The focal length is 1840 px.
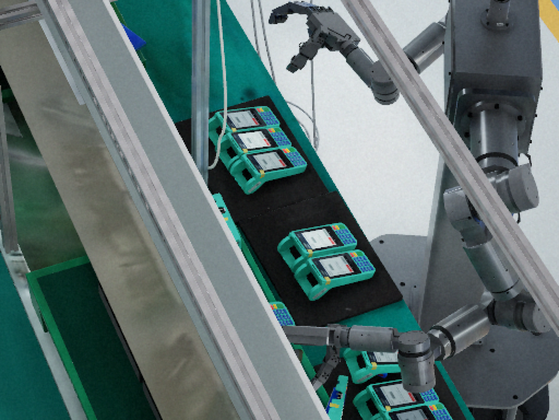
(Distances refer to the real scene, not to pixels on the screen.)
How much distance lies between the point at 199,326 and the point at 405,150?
2368 mm

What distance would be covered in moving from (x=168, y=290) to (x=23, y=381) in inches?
15.06

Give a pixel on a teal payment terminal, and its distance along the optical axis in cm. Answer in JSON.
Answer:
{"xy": [358, 264], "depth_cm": 415.4}

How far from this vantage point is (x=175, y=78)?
15.025 feet

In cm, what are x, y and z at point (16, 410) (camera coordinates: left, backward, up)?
(55.8, -390.4, -42.6)

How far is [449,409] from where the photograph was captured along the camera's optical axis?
3.933 metres

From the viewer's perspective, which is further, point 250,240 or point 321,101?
point 321,101

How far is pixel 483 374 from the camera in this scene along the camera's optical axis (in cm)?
438.6

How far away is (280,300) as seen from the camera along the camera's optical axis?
4.127 meters

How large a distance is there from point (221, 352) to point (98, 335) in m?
1.434

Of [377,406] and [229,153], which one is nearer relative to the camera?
[377,406]

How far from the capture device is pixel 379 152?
213.04 inches

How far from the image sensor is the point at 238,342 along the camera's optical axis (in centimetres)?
250.6

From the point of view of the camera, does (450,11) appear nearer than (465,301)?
Yes

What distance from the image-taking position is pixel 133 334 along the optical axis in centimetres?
379.8

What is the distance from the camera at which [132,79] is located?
309.4 centimetres

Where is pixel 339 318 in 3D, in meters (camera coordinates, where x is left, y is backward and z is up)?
(-0.132, -4.084, -0.242)

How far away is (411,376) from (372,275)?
575 mm
